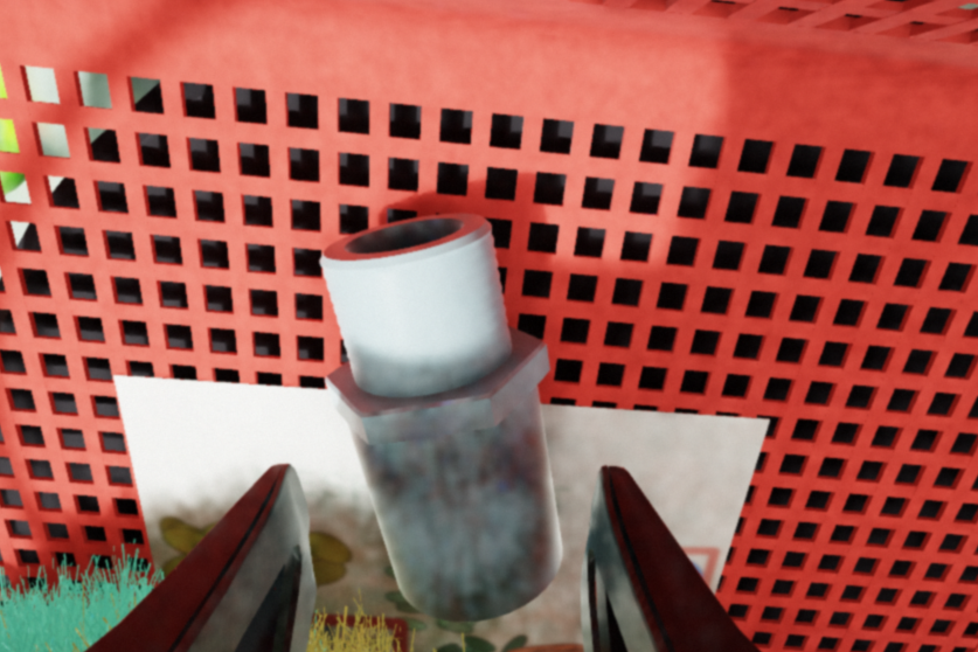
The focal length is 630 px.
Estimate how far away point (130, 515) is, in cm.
13.5
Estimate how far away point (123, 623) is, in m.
0.07
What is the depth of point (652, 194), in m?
0.11
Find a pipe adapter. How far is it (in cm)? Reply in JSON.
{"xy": [466, 484], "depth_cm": 9.2}
